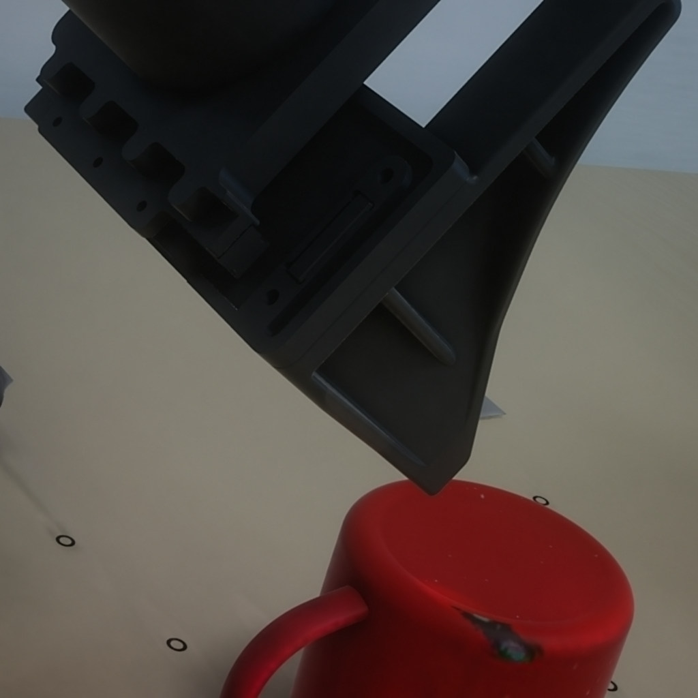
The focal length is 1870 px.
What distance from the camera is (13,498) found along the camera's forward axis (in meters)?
0.601

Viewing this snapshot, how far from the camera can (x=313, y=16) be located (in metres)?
0.341

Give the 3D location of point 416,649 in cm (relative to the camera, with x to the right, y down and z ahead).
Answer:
(1.6, 7.3, 45.4)

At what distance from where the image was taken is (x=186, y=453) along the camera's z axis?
65.6 centimetres

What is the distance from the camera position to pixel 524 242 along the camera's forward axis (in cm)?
36.3

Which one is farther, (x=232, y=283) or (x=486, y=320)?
(x=486, y=320)

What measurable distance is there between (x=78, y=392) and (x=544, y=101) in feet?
1.222

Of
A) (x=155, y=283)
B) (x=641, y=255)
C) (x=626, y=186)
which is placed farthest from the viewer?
(x=626, y=186)

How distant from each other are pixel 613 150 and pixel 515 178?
815 millimetres

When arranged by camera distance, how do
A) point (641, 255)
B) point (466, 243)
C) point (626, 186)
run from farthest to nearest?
point (626, 186), point (641, 255), point (466, 243)

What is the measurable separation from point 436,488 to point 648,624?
0.245 m

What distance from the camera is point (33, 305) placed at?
2.409 ft

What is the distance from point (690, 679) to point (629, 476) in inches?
5.35

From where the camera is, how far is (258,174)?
34.1 centimetres

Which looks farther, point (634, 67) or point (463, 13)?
point (463, 13)

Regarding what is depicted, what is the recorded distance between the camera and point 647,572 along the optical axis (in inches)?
25.93

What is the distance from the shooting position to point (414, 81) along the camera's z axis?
1.078 m

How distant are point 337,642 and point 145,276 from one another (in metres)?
0.341

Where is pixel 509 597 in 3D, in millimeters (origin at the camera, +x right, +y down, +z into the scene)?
(40, 62, 466)

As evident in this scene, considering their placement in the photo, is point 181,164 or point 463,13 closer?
point 181,164

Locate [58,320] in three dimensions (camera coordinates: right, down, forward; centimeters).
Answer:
(-11.3, -1.1, 72.8)

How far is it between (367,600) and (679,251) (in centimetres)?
55.8

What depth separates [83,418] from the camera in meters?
0.661
